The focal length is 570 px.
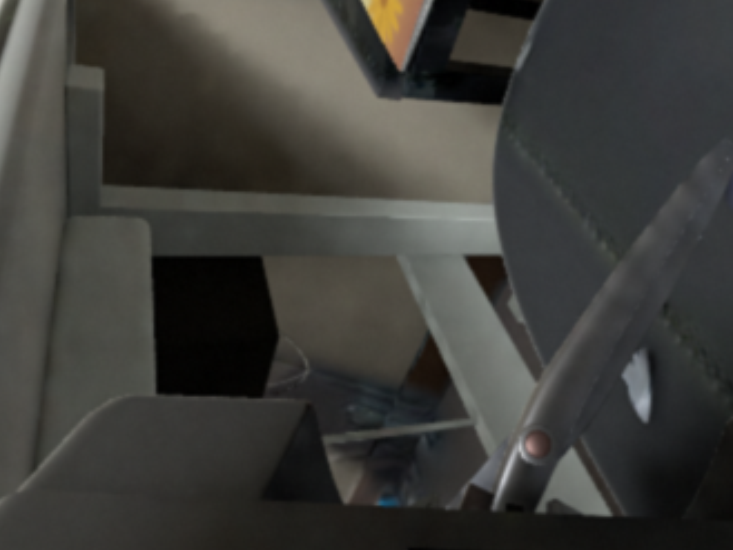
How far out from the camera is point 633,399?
0.877 feet

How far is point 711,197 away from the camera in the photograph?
16.2 cm

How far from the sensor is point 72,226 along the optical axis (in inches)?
22.77

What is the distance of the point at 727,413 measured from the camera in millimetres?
223

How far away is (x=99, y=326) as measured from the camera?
0.51m

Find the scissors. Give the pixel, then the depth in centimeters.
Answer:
(624, 317), 15.6 centimeters

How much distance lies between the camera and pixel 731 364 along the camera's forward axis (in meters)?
0.22

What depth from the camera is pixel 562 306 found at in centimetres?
31.6

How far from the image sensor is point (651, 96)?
0.25 meters

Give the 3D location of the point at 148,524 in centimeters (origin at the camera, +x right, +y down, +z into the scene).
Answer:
(-1.3, 1.6, 4.2)
